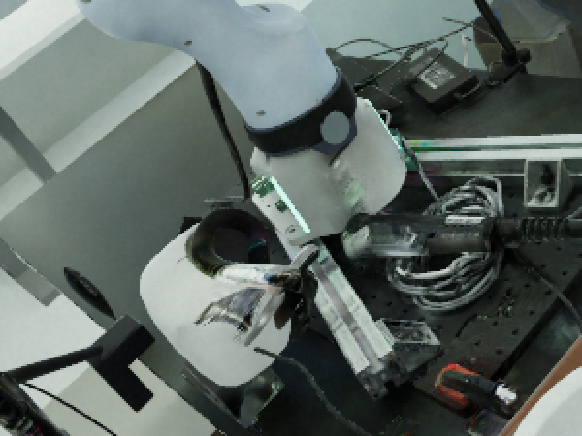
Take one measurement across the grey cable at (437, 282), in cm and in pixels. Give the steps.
True size: about 10.1 cm
Opposite edges: (392, 286), (494, 279)
Apparent size = sqrt((494 - 392)^2 + (286 - 279)^2) = 102 px
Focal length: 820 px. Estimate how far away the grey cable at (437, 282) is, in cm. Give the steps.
Depth = focal length * true size / apparent size = 820 * 10.1 / 102 = 81.2 cm
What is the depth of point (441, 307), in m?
0.786
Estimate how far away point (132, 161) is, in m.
1.485
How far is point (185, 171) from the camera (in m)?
1.347
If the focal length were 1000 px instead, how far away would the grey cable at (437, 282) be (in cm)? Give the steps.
Depth = focal length * true size / apparent size = 1000 * 10.1 / 102 = 99.0 cm
